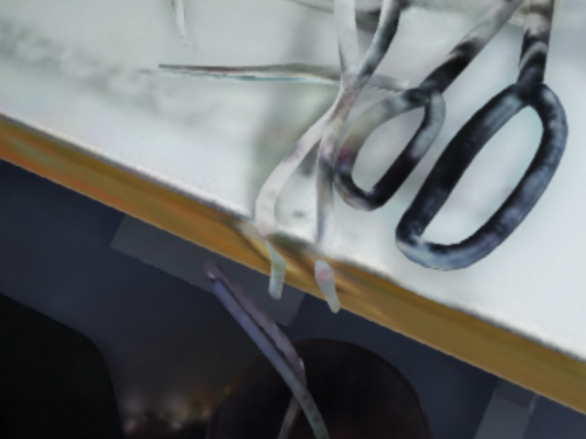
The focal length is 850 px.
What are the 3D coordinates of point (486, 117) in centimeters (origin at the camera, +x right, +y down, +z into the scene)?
(7.1, -3.7, 31.5)

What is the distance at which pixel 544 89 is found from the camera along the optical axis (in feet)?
1.049

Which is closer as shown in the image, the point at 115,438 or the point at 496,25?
the point at 496,25

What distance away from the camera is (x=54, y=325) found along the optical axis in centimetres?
105.5

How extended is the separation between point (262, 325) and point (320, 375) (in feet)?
1.620

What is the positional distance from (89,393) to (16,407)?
0.297 ft

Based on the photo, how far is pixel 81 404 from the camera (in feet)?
3.280

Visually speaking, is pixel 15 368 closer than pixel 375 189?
No

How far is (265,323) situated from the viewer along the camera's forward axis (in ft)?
1.250

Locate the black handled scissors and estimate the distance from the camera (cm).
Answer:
(538, 2), 34.2 cm

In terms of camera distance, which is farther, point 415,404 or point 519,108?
point 415,404

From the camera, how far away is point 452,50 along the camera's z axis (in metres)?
0.335

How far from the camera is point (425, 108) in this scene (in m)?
0.325

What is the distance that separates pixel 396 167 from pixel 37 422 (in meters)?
0.807

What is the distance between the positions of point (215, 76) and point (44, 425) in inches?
29.82

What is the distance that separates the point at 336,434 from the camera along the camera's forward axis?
0.987 meters

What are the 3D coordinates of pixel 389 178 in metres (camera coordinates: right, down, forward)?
(0.035, -0.015, 0.308)

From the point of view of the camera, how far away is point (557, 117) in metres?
0.314
